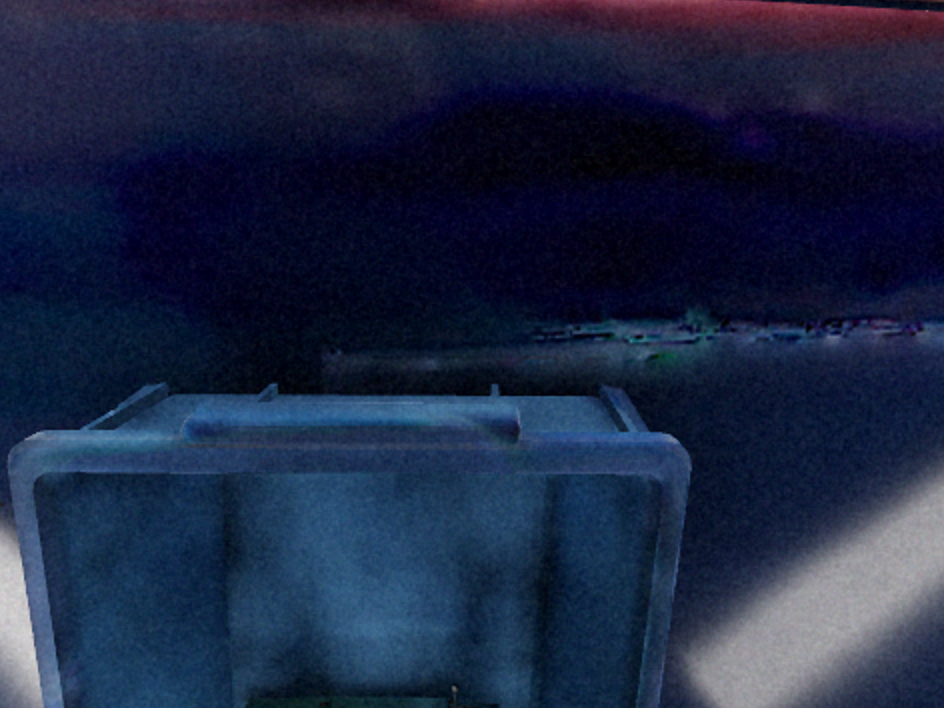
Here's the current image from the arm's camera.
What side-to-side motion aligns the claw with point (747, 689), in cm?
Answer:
8.3 centimeters to the right, approximately.
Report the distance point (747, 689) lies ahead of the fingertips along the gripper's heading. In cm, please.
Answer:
Point (747, 689): 0.5 centimeters.
